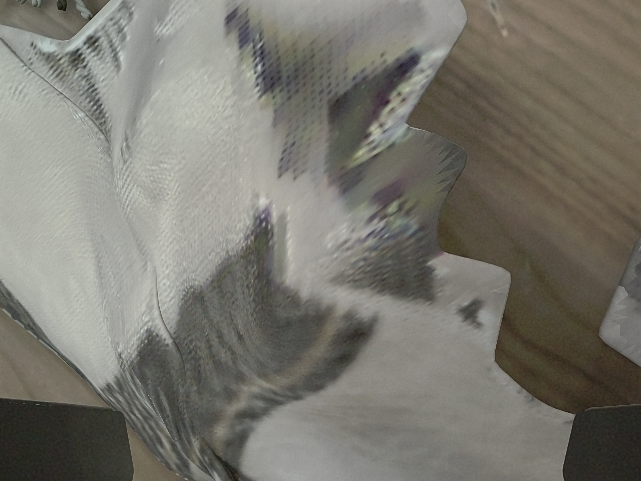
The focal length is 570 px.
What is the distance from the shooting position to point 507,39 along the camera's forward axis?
0.207 m

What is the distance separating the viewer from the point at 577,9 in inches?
8.06

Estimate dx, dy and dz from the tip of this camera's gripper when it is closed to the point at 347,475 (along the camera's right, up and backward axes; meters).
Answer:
(0.003, -0.032, -0.066)

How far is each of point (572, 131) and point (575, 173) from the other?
16mm

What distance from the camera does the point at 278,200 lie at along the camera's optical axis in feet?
0.422

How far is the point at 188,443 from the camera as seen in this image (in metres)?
0.160

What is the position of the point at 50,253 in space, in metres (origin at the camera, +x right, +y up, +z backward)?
(-0.091, -0.004, -0.191)

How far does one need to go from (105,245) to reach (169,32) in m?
0.070

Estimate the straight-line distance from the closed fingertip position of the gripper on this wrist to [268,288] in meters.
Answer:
0.050

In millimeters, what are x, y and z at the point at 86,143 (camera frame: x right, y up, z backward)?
(-77, 32, -185)

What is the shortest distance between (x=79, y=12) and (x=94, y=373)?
0.136m

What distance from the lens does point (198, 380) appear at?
152 millimetres

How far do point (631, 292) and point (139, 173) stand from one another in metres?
0.141

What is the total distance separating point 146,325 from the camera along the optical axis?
162 millimetres

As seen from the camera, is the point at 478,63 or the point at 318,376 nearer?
the point at 318,376

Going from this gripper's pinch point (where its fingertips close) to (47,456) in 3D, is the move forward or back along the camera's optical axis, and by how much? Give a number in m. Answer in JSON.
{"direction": "back", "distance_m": 0.023}

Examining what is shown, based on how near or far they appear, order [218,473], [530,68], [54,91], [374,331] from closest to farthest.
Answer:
1. [374,331]
2. [218,473]
3. [54,91]
4. [530,68]

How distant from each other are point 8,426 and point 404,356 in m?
0.090

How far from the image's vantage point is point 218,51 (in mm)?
159

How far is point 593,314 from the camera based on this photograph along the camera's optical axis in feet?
0.681

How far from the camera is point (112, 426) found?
7.2 centimetres

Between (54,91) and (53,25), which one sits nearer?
(54,91)

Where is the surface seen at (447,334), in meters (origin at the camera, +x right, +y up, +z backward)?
(0.028, -0.021, -0.126)

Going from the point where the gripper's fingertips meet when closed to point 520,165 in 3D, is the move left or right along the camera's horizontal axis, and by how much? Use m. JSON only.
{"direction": "right", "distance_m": 0.070}

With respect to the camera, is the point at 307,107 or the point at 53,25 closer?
the point at 307,107

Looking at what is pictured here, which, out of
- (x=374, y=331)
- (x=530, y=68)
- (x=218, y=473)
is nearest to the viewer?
(x=374, y=331)
